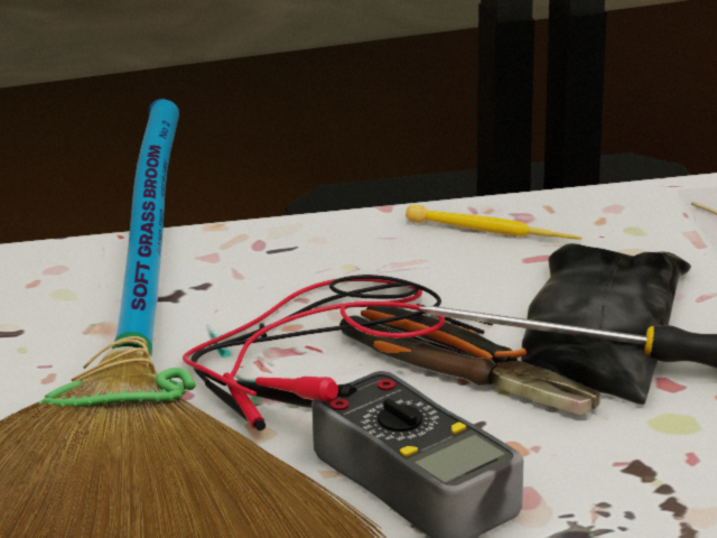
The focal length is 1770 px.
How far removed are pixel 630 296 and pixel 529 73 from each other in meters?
1.046

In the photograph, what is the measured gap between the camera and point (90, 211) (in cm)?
313.4

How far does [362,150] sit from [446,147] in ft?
0.523

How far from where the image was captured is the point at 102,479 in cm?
103.4

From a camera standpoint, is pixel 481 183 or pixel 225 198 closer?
pixel 481 183

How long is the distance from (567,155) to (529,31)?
0.182 meters

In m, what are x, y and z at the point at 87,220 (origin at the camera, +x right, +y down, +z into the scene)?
(-0.473, -0.085, 3.101)

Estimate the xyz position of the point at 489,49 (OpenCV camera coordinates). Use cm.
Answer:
(16.5, -27.7, 224.0)

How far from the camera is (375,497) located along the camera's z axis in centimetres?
104.9

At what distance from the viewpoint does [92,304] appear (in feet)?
4.175

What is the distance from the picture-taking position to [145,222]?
4.368ft

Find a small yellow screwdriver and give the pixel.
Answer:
[512,226]

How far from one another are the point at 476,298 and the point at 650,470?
24.1 centimetres

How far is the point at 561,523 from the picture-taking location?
1.021 m

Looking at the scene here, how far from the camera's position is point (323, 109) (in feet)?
11.614

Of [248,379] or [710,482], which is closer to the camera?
[710,482]

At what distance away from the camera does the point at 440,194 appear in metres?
2.585

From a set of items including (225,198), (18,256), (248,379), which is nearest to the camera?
(248,379)
